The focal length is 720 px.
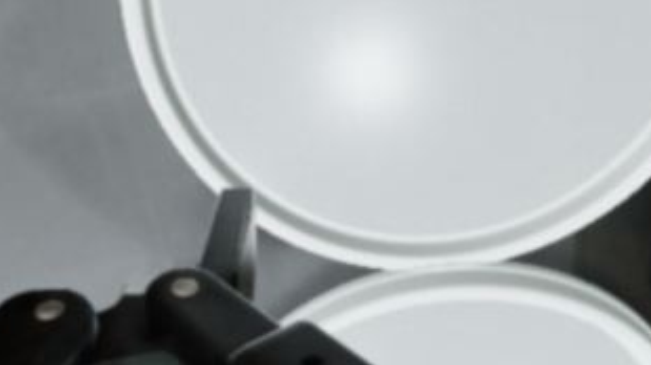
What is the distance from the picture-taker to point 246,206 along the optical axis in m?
0.14

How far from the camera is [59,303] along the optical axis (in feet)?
0.33

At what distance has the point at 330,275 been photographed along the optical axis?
0.17 meters

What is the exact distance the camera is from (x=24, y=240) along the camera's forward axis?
0.16 meters

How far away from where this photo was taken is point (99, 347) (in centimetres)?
10.2

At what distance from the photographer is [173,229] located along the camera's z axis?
162mm

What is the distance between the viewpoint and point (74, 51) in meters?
0.14

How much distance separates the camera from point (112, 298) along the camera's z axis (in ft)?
0.56
